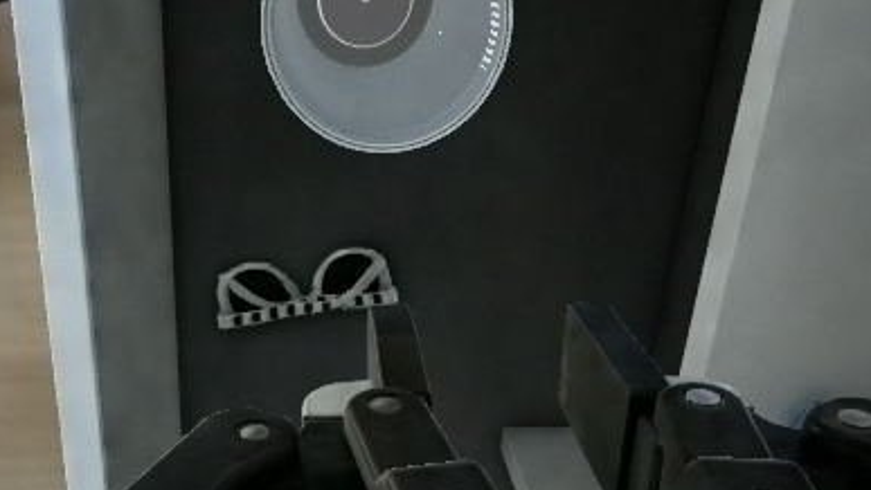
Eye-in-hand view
The separation between the fingertips and the clear cup near x=430, y=21 measures 424 mm.
The separation between the fingertips and the spot at pixel x=863, y=369 measures 256 mm.
The separation between the fingertips and the spot at pixel x=219, y=34 measures 435 mm.
